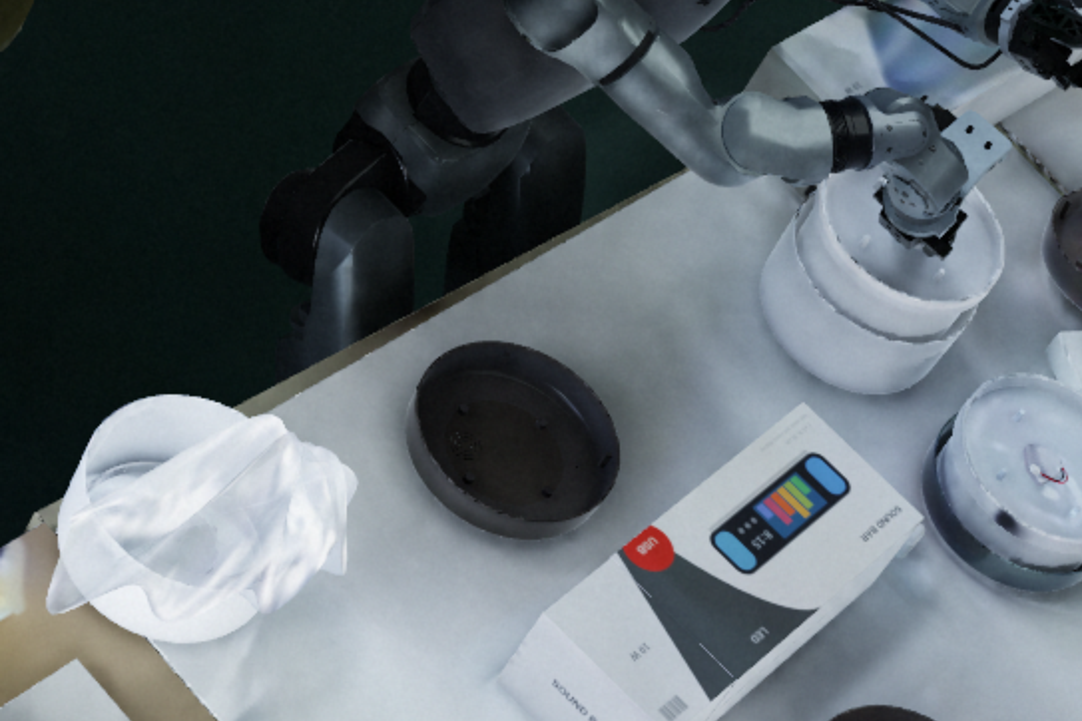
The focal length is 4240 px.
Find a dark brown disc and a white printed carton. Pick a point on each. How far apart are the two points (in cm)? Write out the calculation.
Dark brown disc: pixel (558, 465), depth: about 339.3 cm
White printed carton: pixel (770, 566), depth: about 329.4 cm
Offset in the image plane: about 18.5 cm
Depth offset = 339.3 - 329.4 = 9.9 cm
Distance = sqrt(offset in the image plane^2 + depth offset^2) = sqrt(18.5^2 + 9.9^2) = 21.0 cm
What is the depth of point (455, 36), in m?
3.380
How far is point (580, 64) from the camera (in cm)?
321.4
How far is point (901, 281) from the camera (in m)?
3.514
